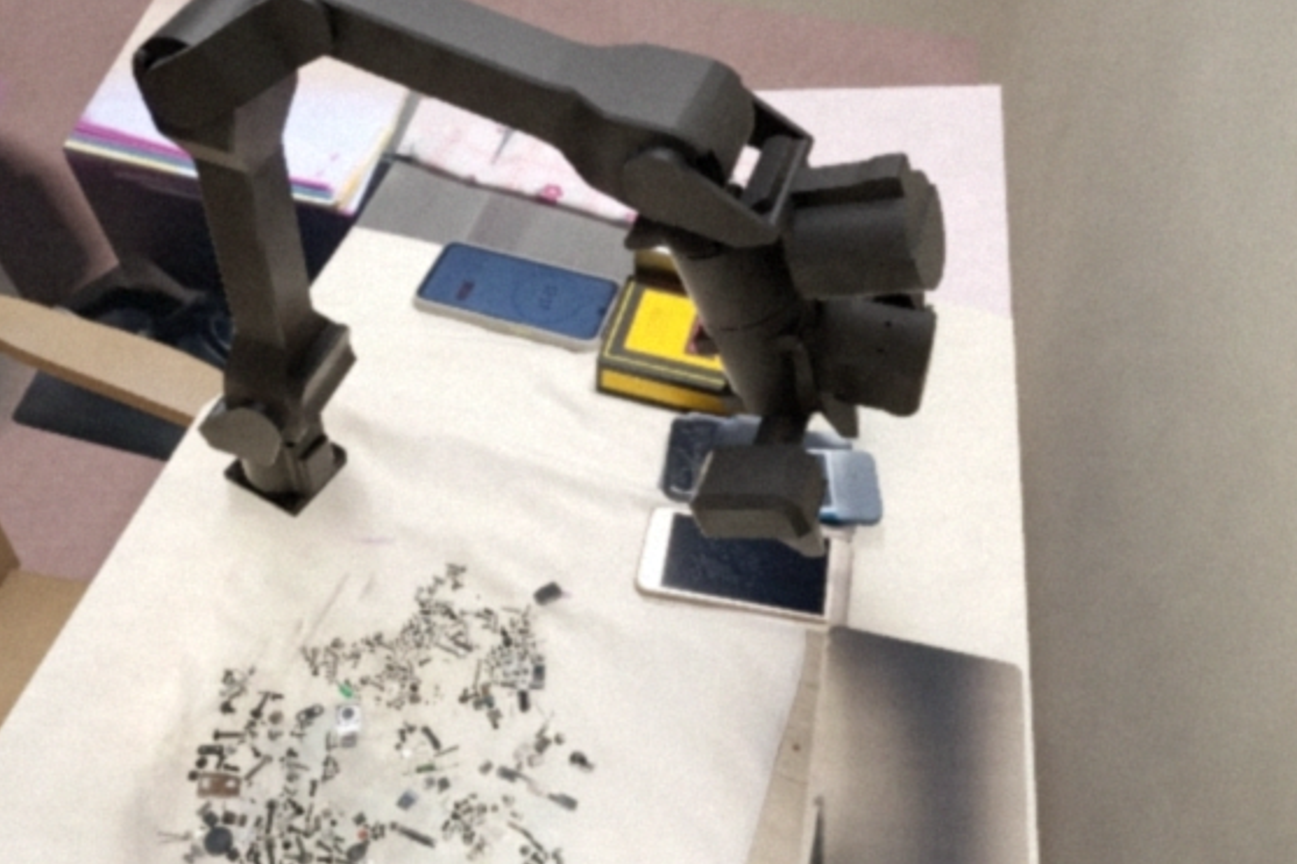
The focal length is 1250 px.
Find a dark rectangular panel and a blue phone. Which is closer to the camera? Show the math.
Dark rectangular panel: pixel (886, 860), depth ≈ 74.0 cm
Blue phone: pixel (471, 287), depth ≈ 104.5 cm
Comparison: 74.0 < 104.5
Closer: dark rectangular panel
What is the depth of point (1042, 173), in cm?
185.3
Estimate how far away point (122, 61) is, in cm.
126.0
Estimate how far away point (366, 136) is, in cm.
120.1
